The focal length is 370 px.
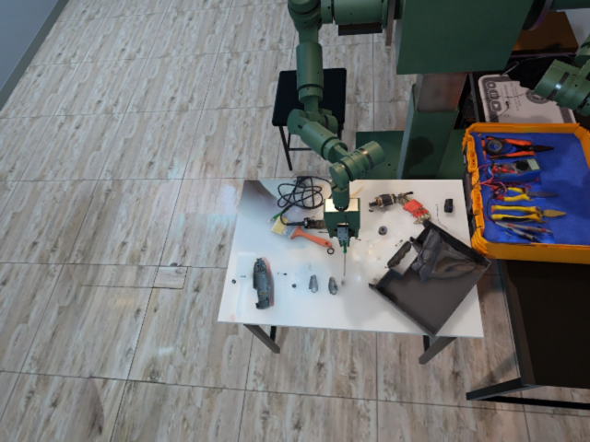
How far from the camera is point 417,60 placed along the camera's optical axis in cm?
105.9

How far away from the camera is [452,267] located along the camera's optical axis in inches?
42.72

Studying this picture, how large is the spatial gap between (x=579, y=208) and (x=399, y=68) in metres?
0.669

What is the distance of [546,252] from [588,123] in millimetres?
606

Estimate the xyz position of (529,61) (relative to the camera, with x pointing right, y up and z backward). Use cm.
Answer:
(93.2, 63.6, -148.6)

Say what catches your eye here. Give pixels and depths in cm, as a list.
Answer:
- blue multimeter [503,175]: 113.9 cm
- yellow toolbox [572,195]: 112.1 cm
- dark open box [435,295]: 106.5 cm

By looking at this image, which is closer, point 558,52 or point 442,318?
point 442,318

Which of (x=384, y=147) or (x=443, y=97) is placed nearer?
(x=443, y=97)

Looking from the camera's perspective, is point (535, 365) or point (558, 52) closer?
point (535, 365)

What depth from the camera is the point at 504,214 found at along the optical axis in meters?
1.113

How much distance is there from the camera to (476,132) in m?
1.262

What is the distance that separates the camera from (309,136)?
0.935 meters

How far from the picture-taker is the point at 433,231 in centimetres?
109.8

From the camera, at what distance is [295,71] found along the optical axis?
204.1 centimetres

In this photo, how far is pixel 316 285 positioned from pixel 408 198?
418 mm

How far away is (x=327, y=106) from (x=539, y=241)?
1166 millimetres

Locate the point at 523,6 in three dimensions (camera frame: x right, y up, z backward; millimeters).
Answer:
(550, 517, -902)

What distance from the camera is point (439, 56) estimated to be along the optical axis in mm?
1042
